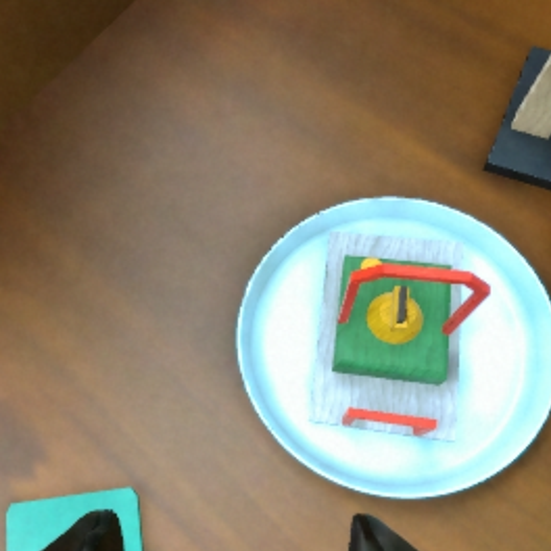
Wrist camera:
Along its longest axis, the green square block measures 12.8 centimeters.
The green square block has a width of 8.4 centimeters.
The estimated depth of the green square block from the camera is 31.6 centimeters.
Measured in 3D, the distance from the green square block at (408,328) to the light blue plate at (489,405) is 7.2 centimeters.
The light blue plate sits 33.0 centimeters from the camera.
